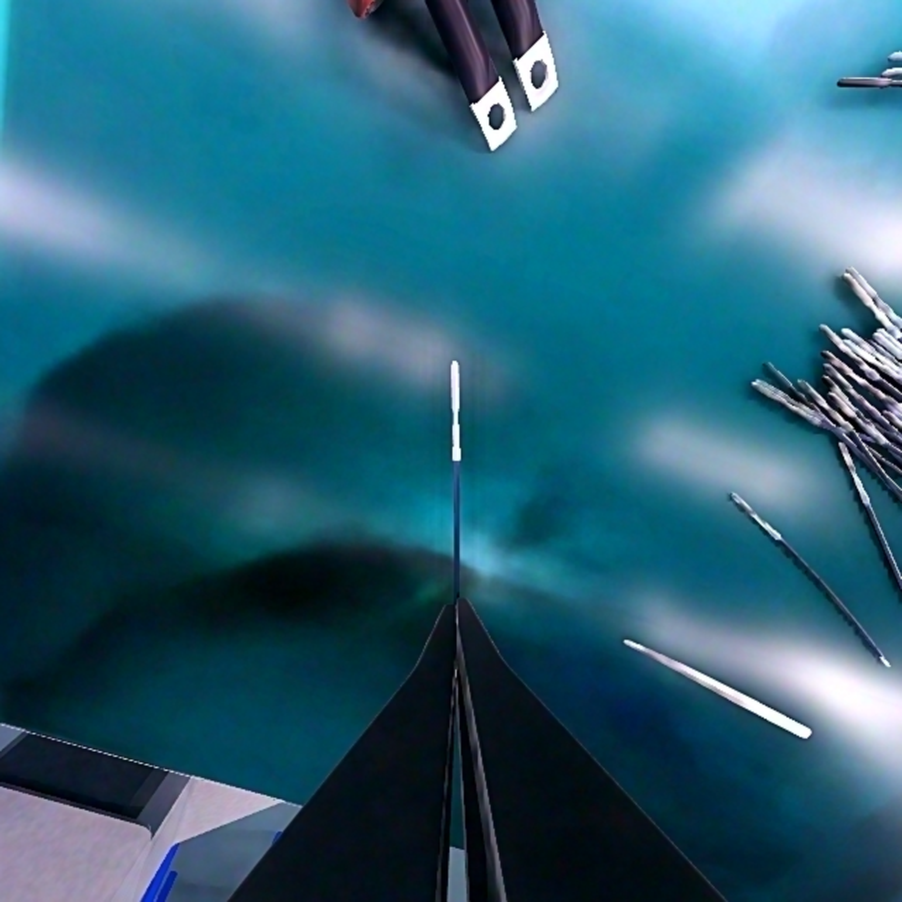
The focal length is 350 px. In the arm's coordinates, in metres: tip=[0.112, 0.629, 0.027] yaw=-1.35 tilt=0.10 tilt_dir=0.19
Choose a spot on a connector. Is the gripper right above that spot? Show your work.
Connector: at (488, 81)
Where the gripper would land: (454, 583)
Offset right in the image ≈ 0.006 m
Offset up in the image ≈ 0.136 m
Image right, in the arm's axes = (cos(yaw), sin(yaw)) = (cos(-1.35), sin(-1.35)) = (0.219, -0.976)
Image up, in the arm's axes = (-sin(yaw), cos(yaw)) = (0.976, 0.219)
Move = offset right · image right + offset up · image up = 0.006 · (0.219, -0.976) + 0.136 · (0.976, 0.219) = (0.134, 0.024) m
Goal = tip + move = (0.112, 0.629) + (0.134, 0.024) = (0.246, 0.653) m
Distance to move = √(0.134² + 0.024²) = 0.136 m
Lined up (within 0.02 m)? 0.136 ≥ 0.02, so no
